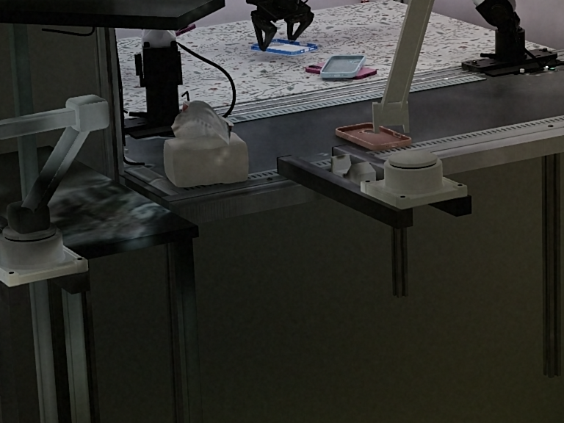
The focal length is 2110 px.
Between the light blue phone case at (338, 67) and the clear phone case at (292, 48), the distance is 0.5 ft.
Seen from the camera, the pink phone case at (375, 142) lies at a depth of 12.6 ft.
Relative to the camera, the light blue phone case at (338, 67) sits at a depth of 14.4 ft.
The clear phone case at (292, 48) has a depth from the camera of 14.8 ft.
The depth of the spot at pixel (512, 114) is 13.2 ft.
